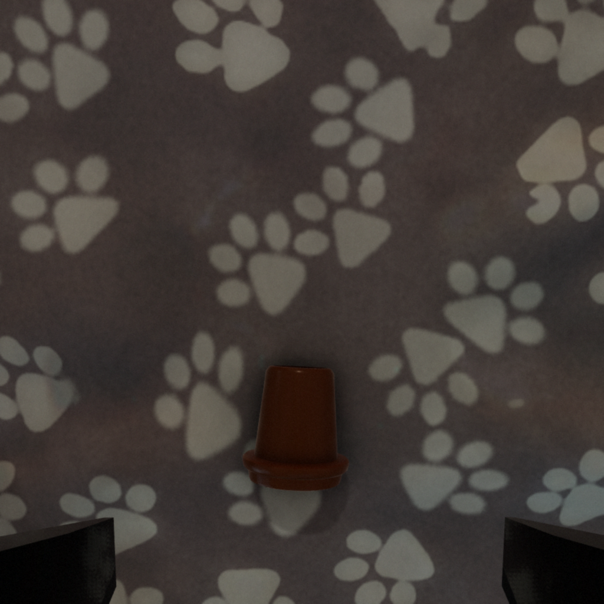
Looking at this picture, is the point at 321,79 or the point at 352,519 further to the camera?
the point at 352,519

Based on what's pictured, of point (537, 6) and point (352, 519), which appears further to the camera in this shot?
point (352, 519)

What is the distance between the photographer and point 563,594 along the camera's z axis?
6.1 centimetres

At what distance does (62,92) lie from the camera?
0.162 m

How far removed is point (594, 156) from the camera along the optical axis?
0.155 meters

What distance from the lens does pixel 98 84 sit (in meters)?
0.162

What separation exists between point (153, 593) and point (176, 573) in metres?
0.011

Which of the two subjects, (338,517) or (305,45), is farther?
(338,517)

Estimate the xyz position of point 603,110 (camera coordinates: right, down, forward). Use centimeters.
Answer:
(8.5, -5.4, 15.7)

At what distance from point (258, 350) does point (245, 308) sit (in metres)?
0.014

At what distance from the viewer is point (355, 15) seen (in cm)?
15.5

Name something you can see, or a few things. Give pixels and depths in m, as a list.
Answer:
- small reddish-brown cylinder (304,391): 0.153 m

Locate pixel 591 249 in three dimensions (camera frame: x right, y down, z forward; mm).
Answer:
(84, -15, 162)

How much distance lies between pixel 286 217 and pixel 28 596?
12.7 cm

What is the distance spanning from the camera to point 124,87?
0.530 feet

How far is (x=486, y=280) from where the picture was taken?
0.543 ft

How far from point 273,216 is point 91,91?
0.210 feet

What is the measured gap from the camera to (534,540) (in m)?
0.067
